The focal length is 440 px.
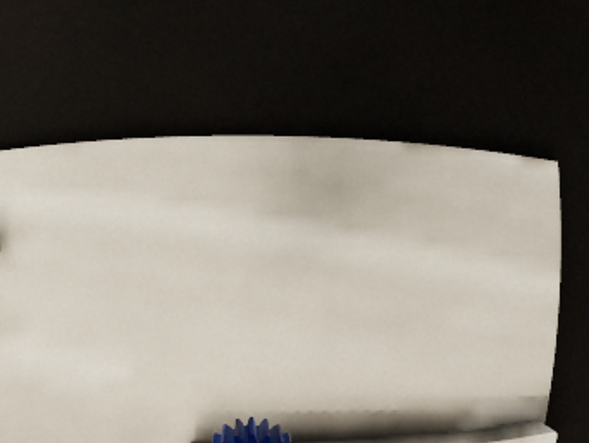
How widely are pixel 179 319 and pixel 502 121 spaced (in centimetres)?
15.4

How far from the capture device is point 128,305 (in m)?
0.14

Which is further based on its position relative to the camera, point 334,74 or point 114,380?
point 334,74

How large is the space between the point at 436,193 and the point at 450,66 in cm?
5.9

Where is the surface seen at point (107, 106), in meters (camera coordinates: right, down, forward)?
(-0.072, -0.047, 0.158)

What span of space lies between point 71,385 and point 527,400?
18.6 centimetres

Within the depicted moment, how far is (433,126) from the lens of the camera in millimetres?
170

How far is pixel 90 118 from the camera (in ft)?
0.51

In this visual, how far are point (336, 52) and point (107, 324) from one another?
0.14 m

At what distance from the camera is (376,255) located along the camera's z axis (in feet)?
0.51

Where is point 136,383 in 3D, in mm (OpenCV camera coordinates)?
(-57, 58, 143)

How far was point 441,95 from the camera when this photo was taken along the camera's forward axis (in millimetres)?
171

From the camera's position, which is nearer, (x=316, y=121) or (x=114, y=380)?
(x=114, y=380)

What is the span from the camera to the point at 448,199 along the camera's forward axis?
16.0 centimetres

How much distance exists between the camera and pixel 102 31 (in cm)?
16.0

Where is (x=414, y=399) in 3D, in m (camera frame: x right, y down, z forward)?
(0.047, 0.066, 0.153)

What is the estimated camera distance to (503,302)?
15.9 centimetres

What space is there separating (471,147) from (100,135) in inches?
5.79

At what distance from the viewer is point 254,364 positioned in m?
0.15

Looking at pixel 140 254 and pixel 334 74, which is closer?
pixel 140 254

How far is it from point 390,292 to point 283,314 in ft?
0.13
